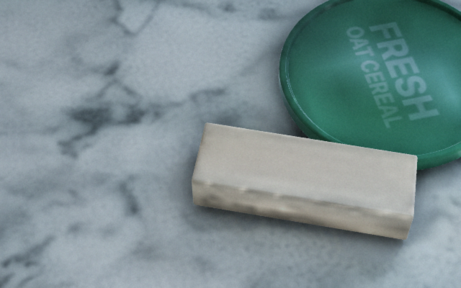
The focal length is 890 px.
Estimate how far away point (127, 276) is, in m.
0.295
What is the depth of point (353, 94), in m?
0.331
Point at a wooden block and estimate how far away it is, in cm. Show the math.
Pixel: (314, 185)
Edges: (196, 161), (414, 198)
Size in pixels = √((414 − 196)² + (198 − 161)²) = 221 px
True size ≈ 7.3 cm
Depth = focal length × true size / size in pixels = 890 × 7.3 / 221 = 29.4 cm
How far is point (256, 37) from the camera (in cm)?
35.6
